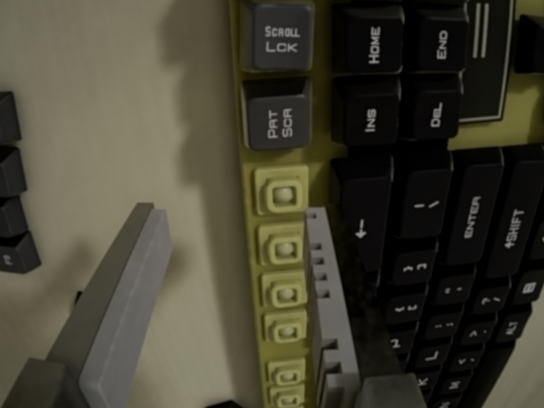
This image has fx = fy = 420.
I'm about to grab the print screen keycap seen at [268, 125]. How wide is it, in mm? 17 mm
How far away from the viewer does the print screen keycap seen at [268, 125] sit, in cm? 10.0 cm
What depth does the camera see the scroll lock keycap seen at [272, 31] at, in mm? 91 mm
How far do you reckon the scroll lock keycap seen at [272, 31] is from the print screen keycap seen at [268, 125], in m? 0.023 m
